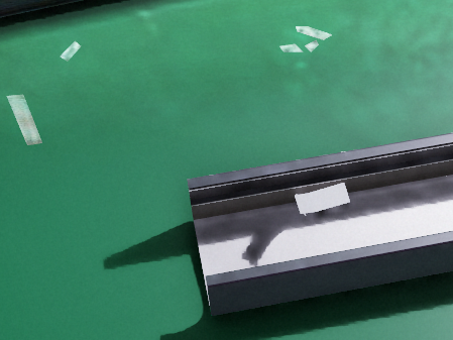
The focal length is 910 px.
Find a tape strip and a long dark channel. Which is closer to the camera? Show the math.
Tape strip: at (339, 190), depth: about 43.9 cm
Long dark channel: at (410, 197), depth: about 48.5 cm
Depths: 43.9 < 48.5
Closer: tape strip
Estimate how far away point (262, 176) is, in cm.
44.2
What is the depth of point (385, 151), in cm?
44.7
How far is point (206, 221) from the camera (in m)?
0.478
